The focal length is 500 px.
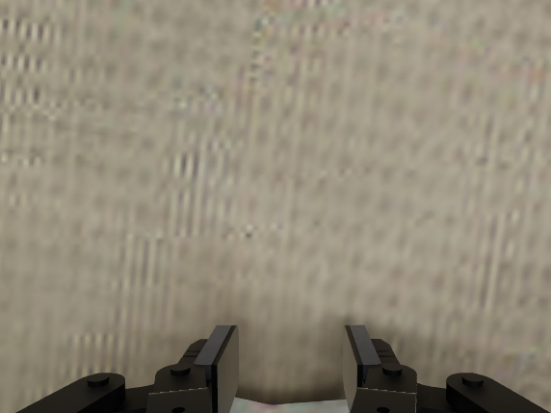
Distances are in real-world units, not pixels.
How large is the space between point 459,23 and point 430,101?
0.029 meters

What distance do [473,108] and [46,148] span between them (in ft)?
0.508

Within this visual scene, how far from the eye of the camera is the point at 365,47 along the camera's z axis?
0.177 meters

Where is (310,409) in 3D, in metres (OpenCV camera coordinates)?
(0.013, 0.075, 0.184)

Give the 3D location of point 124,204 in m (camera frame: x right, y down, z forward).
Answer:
(-0.055, -0.001, 0.187)

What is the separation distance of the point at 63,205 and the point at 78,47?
0.187ft

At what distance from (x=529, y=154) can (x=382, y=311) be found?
0.078 m

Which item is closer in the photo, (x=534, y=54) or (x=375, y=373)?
(x=375, y=373)

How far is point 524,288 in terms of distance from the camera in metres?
0.181

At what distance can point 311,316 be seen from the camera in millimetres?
186

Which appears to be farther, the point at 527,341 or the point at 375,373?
the point at 527,341

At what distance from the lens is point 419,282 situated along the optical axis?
0.183m

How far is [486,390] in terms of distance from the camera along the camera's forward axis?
0.112m

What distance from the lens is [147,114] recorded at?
18.3 centimetres

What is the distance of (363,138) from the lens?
18.0 cm

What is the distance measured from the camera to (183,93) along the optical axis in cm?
18.2

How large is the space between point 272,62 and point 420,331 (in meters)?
0.113

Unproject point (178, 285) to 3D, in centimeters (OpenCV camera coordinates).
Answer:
(-3.6, 2.9, 18.8)

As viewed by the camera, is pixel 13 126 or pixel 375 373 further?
pixel 13 126

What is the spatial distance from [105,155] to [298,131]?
0.070m

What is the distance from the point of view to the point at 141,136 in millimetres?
184
